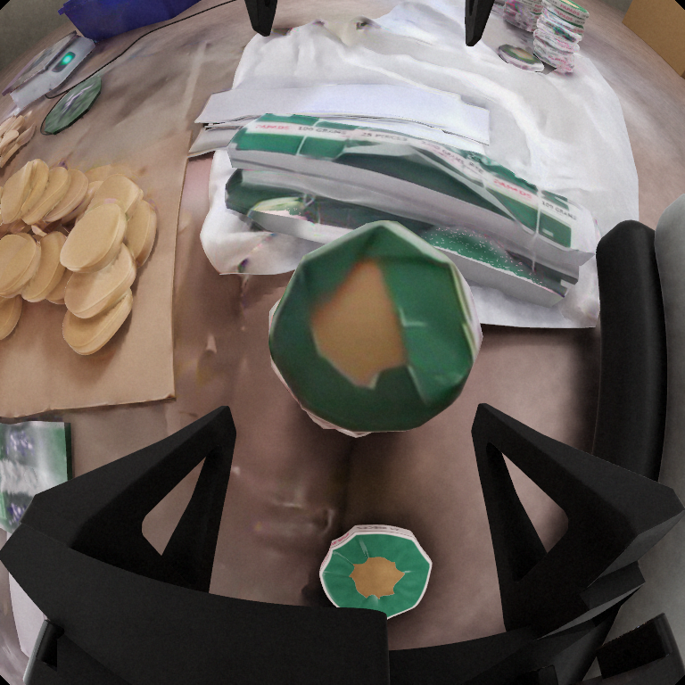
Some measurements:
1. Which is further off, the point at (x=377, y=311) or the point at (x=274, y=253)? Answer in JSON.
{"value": "point at (x=274, y=253)"}
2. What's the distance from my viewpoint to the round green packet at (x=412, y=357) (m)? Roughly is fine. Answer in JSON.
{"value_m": 0.14}
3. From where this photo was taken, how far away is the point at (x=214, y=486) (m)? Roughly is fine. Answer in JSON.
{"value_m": 0.09}
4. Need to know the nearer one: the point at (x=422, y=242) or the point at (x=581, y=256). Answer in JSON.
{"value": "point at (x=422, y=242)"}
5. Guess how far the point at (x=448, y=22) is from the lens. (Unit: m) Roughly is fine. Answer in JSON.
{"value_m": 0.42}
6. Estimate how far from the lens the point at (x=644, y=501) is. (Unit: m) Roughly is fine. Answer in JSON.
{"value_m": 0.04}
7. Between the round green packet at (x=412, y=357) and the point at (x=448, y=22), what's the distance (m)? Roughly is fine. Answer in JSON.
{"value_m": 0.74}
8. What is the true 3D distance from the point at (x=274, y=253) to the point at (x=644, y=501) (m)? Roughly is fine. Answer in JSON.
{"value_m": 0.30}
